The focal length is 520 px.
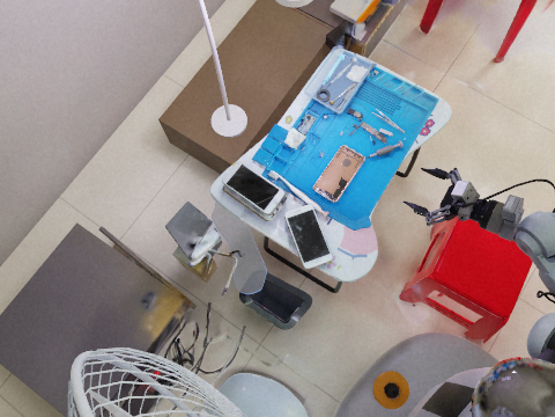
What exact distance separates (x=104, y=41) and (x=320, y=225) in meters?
0.91

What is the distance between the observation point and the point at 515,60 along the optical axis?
1.96 metres

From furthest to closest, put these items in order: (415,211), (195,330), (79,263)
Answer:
(195,330), (79,263), (415,211)

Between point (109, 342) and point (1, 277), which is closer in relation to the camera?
point (109, 342)

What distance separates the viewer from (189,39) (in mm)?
2034

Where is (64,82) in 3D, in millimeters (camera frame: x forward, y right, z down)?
(1567, -644, -379)

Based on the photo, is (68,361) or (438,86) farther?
(438,86)

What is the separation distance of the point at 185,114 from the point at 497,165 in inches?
43.63

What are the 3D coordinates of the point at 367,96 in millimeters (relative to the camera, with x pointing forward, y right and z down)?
(1452, 253, -314)

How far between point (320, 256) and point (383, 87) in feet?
1.74

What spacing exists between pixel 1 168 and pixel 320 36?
1130mm

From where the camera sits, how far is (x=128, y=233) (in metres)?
1.81

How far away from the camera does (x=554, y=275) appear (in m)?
1.07

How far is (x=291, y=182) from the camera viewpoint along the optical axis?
1.37 metres

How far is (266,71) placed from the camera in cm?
179.6

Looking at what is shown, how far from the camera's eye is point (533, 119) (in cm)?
187.6

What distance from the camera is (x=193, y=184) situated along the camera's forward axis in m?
1.86
